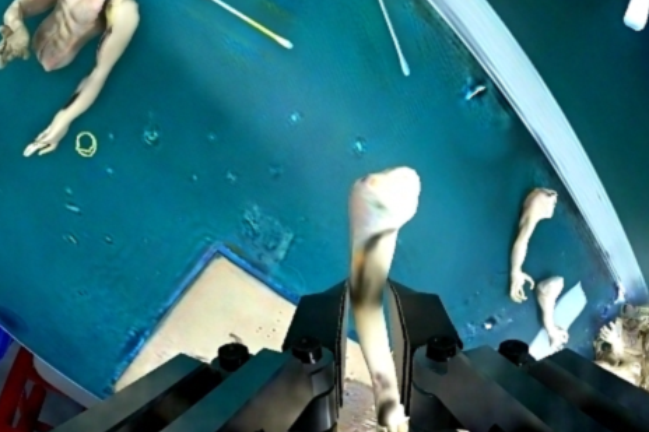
> Project the fingertip-to-cream figure torso located at (79, 18) vector onto the approach axis: how long is it?
0.6 inches.
> Would you say the cream figure torso located at (79, 18) is left or right of the gripper?
Left.
> up or down, end-effector frame, gripper line to the cream figure torso located at (79, 18), how far
Up by 4.5 inches.
